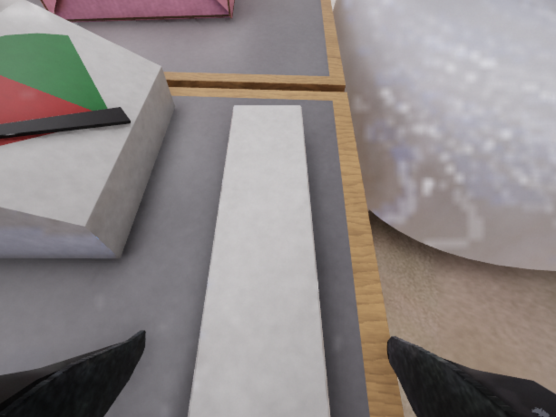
Operator: Let me know the depth of pixel 128,112.
Robot: roughly 14 cm
Operator: Out of pixel 544,202 and the slab @ 276,272, which one is the farther away?
Robot: pixel 544,202
Operator: farther from camera: pixel 227,250 or pixel 191,54?
Robot: pixel 191,54
Operator: How far is the slab @ 276,272 away from pixel 318,7?
Robot: roughly 33 cm
Operator: How far does pixel 318,7 lie from the point of view of this shot?
Robot: roughly 31 cm
Operator: What is the distance between the camera and pixel 238,11?
Robot: roughly 30 cm
